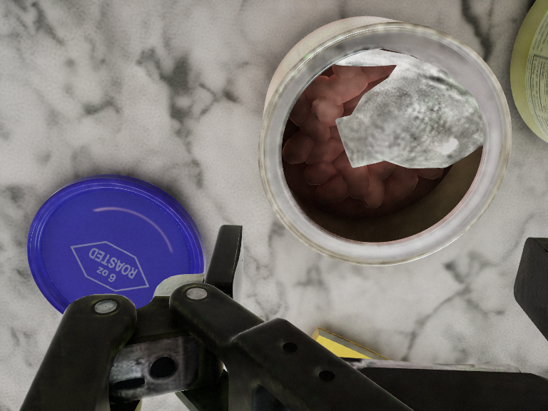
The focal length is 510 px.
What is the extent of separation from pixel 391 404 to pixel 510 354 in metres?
0.234

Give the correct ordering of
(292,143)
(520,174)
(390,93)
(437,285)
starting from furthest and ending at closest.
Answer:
(437,285), (520,174), (292,143), (390,93)

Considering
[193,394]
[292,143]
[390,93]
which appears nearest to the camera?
[193,394]

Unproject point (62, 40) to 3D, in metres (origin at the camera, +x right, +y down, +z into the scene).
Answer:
(-0.090, -0.070, 0.218)

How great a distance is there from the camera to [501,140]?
17.2 centimetres

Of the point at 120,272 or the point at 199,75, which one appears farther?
the point at 120,272

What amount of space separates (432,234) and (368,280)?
80 mm

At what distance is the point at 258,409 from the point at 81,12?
18.5cm

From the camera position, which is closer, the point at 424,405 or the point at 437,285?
the point at 424,405

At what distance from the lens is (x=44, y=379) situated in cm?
8.5

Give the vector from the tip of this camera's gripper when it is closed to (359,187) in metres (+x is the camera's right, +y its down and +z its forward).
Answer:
(0.002, -0.019, 0.041)

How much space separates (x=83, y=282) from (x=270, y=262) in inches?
3.74

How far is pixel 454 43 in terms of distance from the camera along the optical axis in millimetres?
159

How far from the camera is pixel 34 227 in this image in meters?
0.243

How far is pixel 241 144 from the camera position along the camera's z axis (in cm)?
23.4

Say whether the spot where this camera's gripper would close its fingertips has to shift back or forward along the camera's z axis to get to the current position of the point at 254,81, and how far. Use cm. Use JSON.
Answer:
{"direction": "forward", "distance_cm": 5.3}

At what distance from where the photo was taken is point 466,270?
257 mm

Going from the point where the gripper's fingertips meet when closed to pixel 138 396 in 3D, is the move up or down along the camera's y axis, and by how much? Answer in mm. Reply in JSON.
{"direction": "down", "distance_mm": 29}

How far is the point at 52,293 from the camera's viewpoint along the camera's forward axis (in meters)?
0.258

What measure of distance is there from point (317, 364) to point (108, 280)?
19.5cm

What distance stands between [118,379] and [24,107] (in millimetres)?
167

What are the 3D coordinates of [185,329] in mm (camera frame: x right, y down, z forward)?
(-19, 26, 106)

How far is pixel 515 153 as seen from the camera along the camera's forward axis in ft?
0.767

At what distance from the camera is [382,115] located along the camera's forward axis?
17.8 centimetres

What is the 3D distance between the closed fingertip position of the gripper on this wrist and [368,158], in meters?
0.032

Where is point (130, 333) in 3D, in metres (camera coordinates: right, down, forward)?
(-0.029, 0.026, 0.104)
